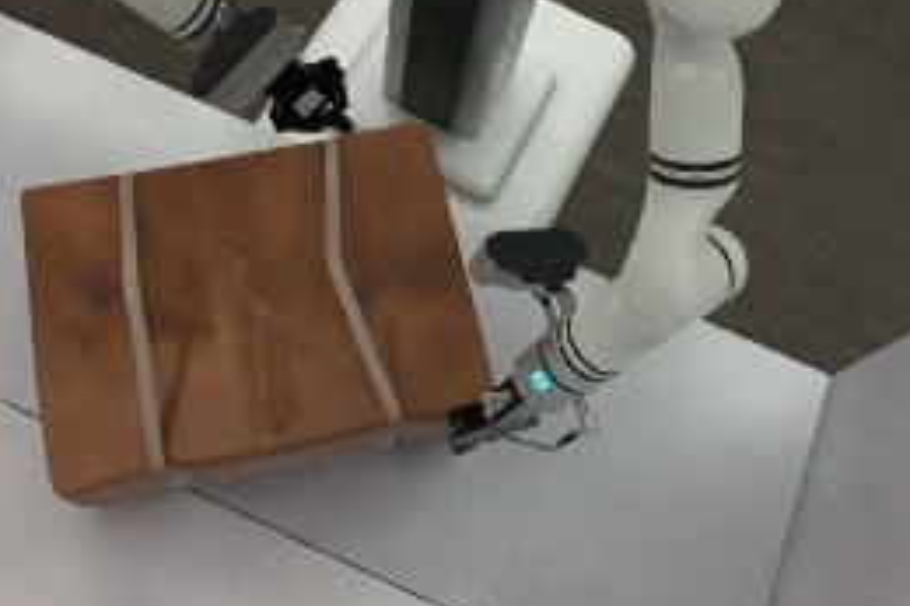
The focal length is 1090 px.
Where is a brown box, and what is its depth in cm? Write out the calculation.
Pixel: (194, 260)
Opposite edges: (224, 158), (278, 468)
Size in the image = √((278 − 224)² + (468 − 158)²) = 315 px
Real size ≈ 29.1 cm
Distance from the camera = focal length × real size ÷ size in the image = 1090 × 29.1 ÷ 315 = 100.7 cm
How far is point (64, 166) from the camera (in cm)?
118.1
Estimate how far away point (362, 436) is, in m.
0.958
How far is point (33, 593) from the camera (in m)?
1.011
